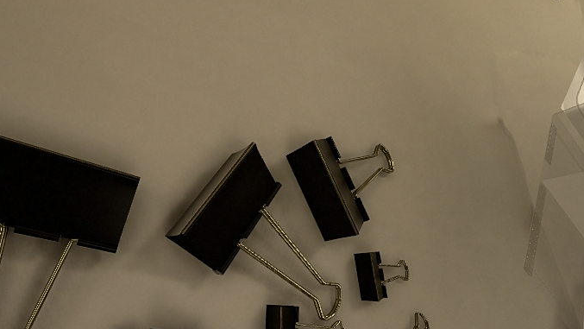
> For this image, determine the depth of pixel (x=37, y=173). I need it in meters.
0.087 m
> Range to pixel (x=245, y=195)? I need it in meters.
0.133 m
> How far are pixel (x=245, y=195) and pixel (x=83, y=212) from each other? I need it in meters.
0.063 m
